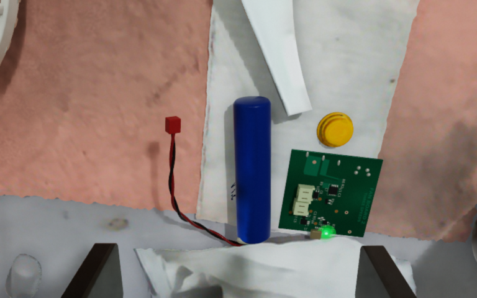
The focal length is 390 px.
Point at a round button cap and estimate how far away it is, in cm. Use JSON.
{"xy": [342, 126], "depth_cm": 19.4}
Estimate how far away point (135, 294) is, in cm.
24.0
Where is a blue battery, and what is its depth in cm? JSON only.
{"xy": [254, 210], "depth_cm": 19.5}
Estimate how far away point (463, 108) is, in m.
0.196
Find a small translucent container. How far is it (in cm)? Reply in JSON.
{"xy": [25, 283], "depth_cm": 23.4}
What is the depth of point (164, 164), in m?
0.209
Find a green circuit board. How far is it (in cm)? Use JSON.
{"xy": [310, 197], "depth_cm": 20.5}
